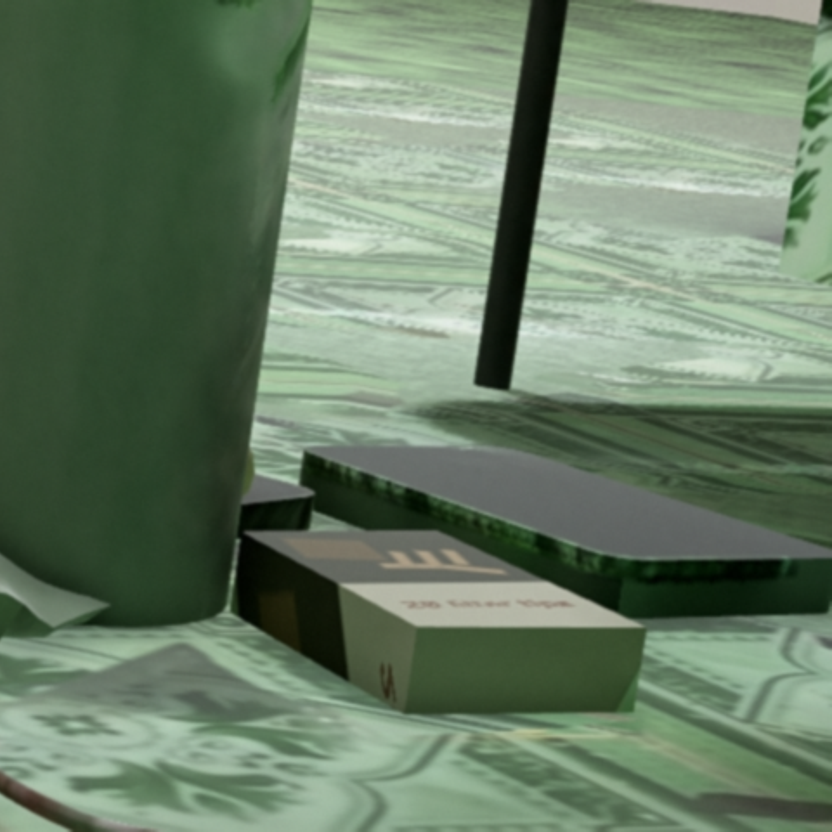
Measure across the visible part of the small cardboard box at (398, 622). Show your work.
Actual span ≈ 9.9 cm
Edge pixels: (244, 622), (633, 622)
Span in pixels = 633 − 244 = 389 px
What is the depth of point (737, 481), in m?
1.310
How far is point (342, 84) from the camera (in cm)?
286.1
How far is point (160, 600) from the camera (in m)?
0.956
